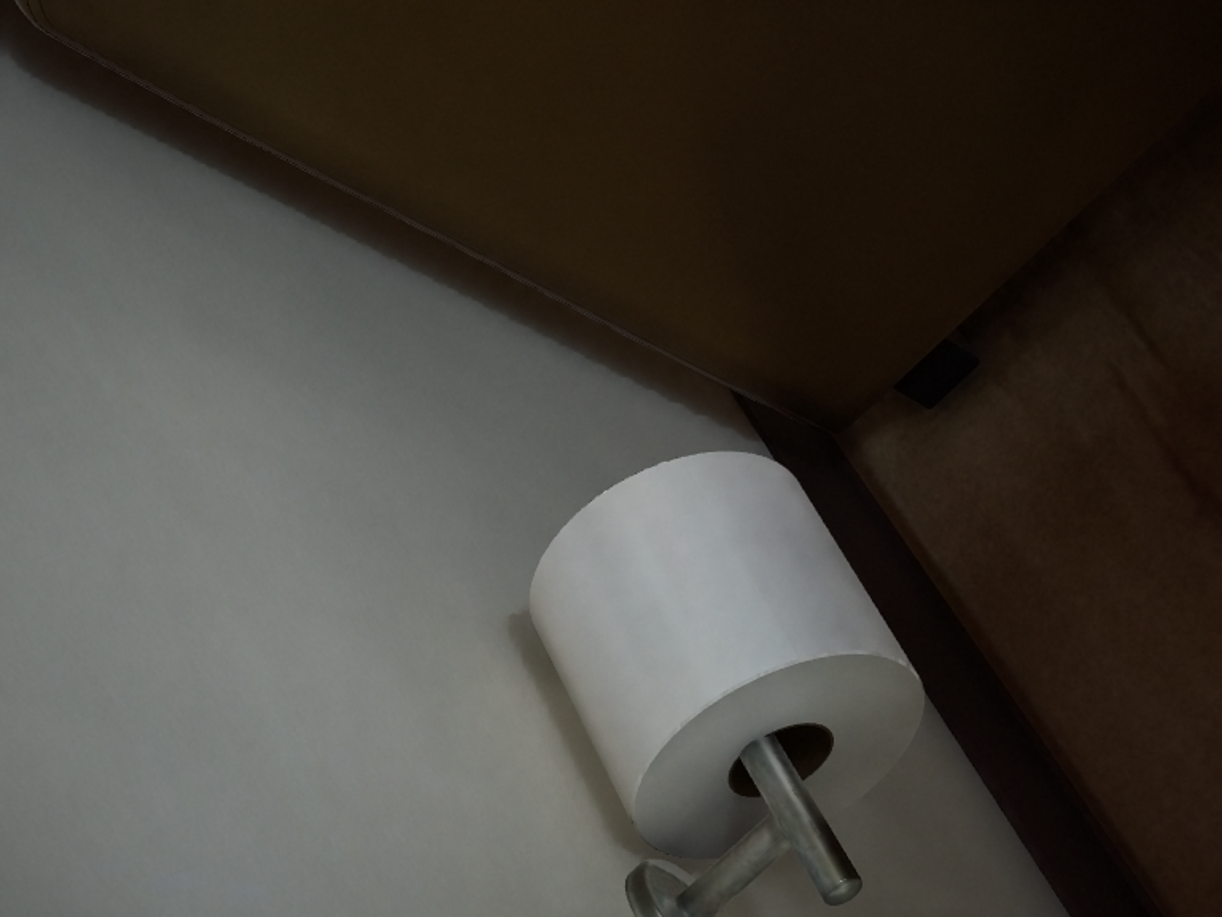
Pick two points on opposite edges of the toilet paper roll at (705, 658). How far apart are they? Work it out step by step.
Real span ≈ 11.4 cm
Edges: (582, 721), (860, 581)
Apparent span = √((860 − 582)² + (721 − 581)²) = 311 px
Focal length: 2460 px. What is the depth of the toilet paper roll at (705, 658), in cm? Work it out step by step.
Depth = focal length × real span / apparent span = 2460 × 11.4 / 311 = 90.2 cm
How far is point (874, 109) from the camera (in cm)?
122.8
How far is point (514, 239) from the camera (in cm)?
119.2
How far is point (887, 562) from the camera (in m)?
1.433
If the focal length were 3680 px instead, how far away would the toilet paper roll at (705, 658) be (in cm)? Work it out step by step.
Depth = focal length × real span / apparent span = 3680 × 11.4 / 311 = 134.9 cm
